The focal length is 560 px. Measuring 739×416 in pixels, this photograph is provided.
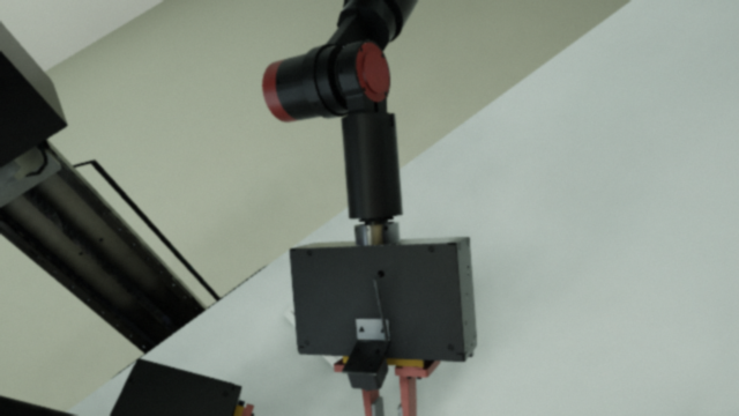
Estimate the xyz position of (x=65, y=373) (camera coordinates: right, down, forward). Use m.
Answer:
(-0.981, 0.534, 1.811)

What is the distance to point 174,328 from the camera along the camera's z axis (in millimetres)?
1106

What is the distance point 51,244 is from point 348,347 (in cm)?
71.1

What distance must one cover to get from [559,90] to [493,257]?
28.5 centimetres

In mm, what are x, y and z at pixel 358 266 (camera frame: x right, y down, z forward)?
(-8, 45, 435)

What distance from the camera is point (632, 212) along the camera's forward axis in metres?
0.579

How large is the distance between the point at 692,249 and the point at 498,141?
0.269m

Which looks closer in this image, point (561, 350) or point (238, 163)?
point (561, 350)

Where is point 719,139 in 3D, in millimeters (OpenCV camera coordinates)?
(377, -74, 605)

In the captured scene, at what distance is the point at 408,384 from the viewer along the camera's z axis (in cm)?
43.8

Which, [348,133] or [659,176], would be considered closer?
[348,133]

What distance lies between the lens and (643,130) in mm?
651

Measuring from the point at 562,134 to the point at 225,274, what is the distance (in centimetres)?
141.7

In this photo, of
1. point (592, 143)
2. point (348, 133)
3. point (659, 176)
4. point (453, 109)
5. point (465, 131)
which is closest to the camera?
point (348, 133)

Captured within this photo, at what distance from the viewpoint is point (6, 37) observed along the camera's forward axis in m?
0.619

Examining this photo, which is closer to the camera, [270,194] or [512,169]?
[512,169]

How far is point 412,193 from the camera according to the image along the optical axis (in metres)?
0.712

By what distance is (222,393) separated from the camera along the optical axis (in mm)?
452

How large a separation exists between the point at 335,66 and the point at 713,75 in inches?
19.66

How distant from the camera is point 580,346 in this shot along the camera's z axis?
50.1cm

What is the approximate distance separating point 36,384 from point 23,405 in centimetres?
168.3

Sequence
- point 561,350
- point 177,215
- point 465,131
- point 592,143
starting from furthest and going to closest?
point 177,215 > point 465,131 > point 592,143 > point 561,350

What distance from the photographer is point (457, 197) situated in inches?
26.78
